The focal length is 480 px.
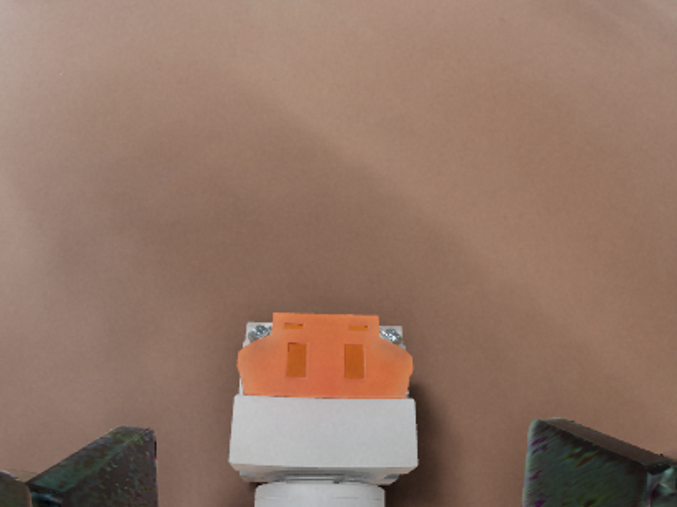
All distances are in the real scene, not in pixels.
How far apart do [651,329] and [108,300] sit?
0.581 ft

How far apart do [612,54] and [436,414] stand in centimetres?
25.1

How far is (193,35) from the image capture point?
21.7cm

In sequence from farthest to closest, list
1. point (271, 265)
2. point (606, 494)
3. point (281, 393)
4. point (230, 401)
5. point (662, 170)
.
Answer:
point (662, 170) > point (271, 265) > point (230, 401) > point (281, 393) > point (606, 494)

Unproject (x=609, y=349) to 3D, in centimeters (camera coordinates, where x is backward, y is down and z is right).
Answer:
(-13.5, 3.1, 8.7)

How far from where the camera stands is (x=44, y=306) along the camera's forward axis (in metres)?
0.128

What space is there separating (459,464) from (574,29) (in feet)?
0.888

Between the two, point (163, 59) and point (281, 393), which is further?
point (163, 59)

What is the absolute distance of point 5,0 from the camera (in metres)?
0.250

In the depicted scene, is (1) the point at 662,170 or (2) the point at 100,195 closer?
(2) the point at 100,195

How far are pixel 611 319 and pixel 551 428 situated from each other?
0.082 meters

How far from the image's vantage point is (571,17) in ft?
0.879

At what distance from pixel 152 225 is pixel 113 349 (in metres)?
0.045

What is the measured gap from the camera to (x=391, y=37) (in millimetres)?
225

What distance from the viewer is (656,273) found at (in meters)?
0.154

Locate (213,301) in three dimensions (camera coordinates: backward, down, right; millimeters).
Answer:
(-136, 14, -36)

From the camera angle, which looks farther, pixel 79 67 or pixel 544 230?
pixel 79 67

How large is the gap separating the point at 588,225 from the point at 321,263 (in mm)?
101

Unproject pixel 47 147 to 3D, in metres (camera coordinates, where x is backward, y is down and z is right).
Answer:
(-0.167, -0.043, -0.118)

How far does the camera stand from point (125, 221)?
149 mm

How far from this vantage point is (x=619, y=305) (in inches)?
5.71

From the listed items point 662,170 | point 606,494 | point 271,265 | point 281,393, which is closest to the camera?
point 606,494

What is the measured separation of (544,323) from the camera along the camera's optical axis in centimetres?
14.0
